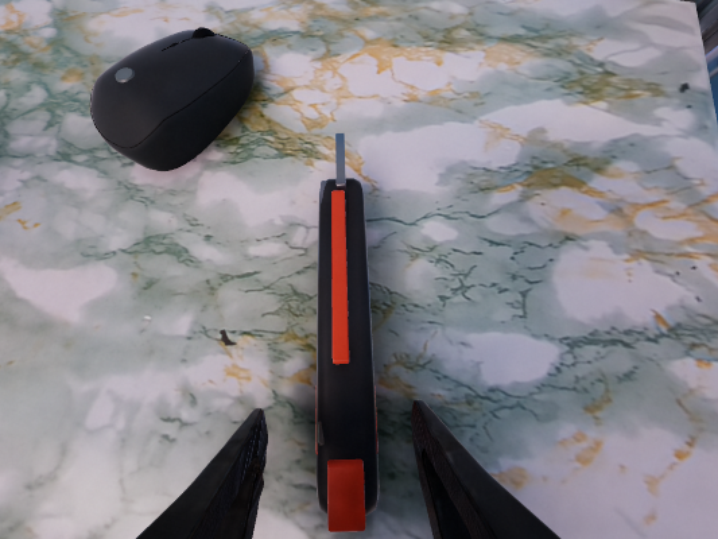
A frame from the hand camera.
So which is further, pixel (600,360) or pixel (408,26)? pixel (408,26)
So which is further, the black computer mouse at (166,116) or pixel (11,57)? pixel (11,57)
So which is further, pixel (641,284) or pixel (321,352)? pixel (641,284)
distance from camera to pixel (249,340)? 113 millimeters
